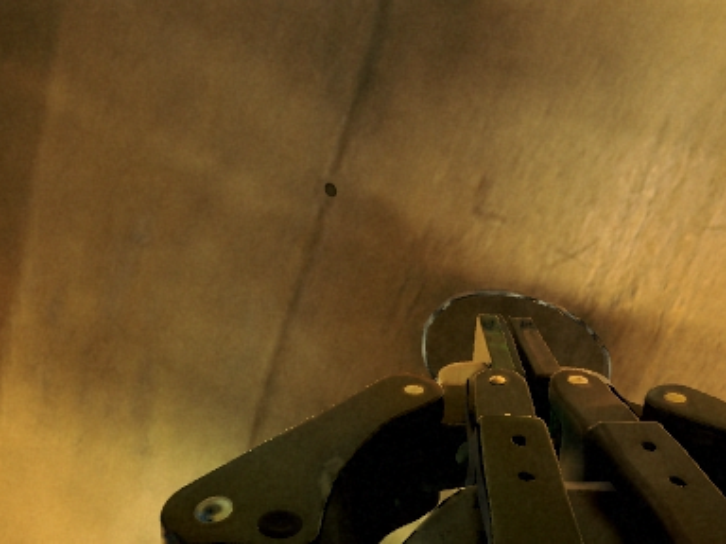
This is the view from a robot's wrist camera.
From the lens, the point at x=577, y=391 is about 120 millimetres away.
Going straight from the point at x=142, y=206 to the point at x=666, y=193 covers 143 millimetres.
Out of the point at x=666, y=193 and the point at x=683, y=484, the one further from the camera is the point at x=666, y=193.
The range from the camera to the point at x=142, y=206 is 170 millimetres.
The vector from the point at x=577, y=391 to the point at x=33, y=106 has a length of 152 millimetres.
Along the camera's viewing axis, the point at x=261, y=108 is 160 millimetres out.
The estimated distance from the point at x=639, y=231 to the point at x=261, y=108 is 108 millimetres.
